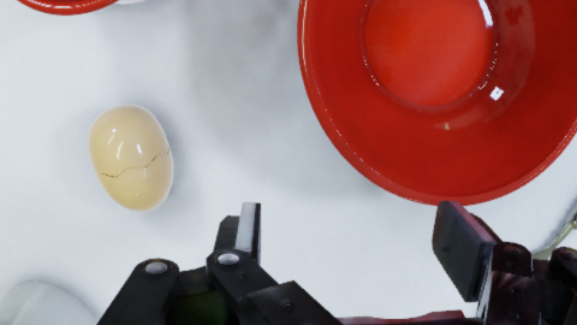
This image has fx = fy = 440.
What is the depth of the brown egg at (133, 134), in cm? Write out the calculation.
Actual size ≈ 4.2 cm
Endpoints: (87, 150), (160, 126)
Apparent size = √((160 - 87)² + (150 - 126)²) = 77 px
Distance = focal length · actual size / apparent size = 440 · 4.2 / 77 = 24.0 cm
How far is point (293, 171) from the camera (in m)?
0.263
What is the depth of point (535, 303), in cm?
7.8
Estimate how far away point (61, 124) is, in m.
0.264
